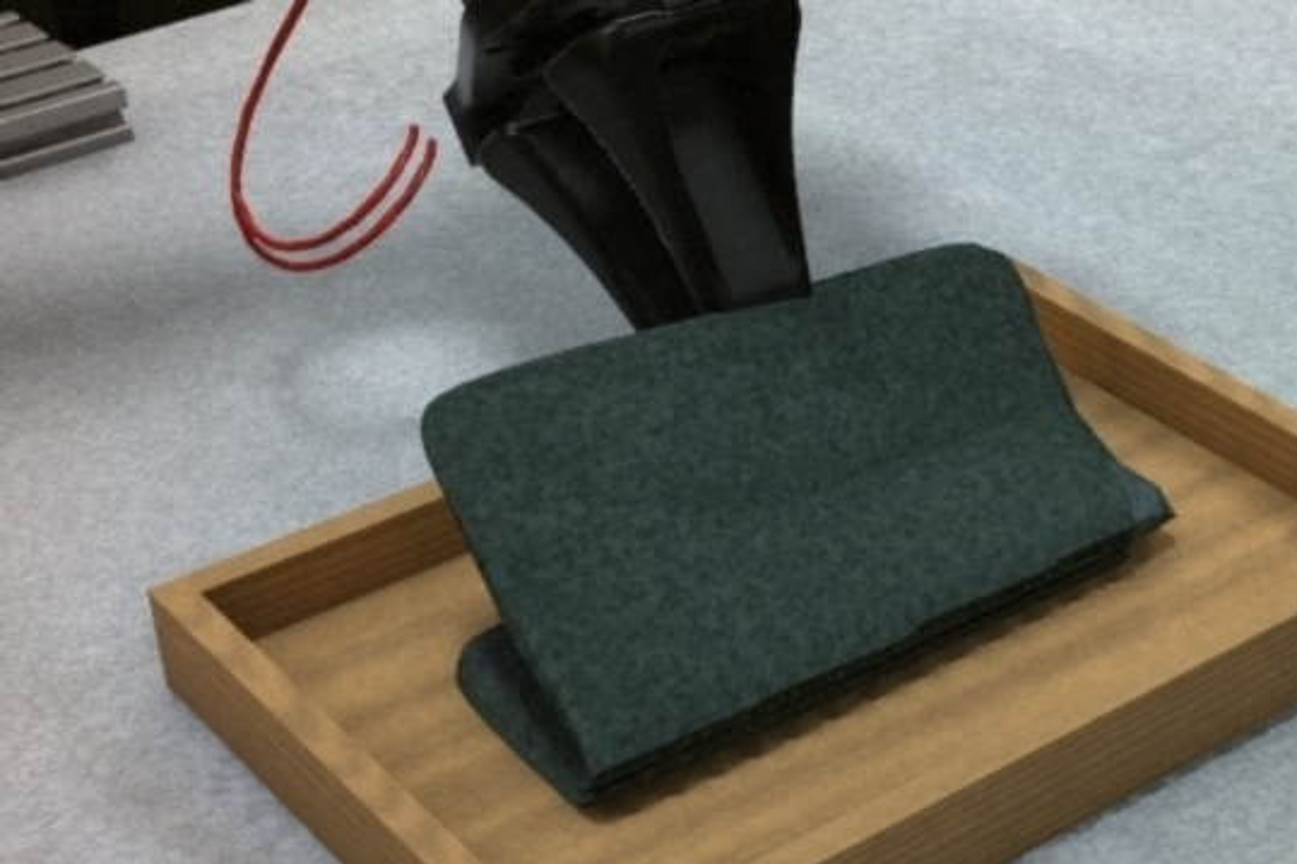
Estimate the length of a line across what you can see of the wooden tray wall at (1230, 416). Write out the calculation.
Physical size ≈ 1.9 cm
Opposite edges: (1211, 452), (1247, 385)
Apparent size = √((1247 − 1211)² + (452 − 385)²) = 76 px
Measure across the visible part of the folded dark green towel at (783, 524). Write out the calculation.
Physical size ≈ 8.6 cm
Opposite edges: (692, 318), (856, 690)
Apparent size = √((856 − 692)² + (690 − 318)²) = 407 px
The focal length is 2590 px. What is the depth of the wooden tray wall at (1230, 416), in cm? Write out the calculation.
Distance = focal length × physical size ÷ apparent size = 2590 × 1.9 ÷ 76 = 64.8 cm
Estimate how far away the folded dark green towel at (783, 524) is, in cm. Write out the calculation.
Distance = focal length × physical size ÷ apparent size = 2590 × 8.6 ÷ 407 = 54.7 cm
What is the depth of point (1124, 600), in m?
0.571
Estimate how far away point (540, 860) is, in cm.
49.8
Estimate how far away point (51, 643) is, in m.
0.574
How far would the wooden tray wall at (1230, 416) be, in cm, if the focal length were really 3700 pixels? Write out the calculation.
Distance = focal length × physical size ÷ apparent size = 3700 × 1.9 ÷ 76 = 92.5 cm
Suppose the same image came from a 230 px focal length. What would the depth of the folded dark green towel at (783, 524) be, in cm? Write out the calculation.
Distance = focal length × physical size ÷ apparent size = 230 × 8.6 ÷ 407 = 4.9 cm
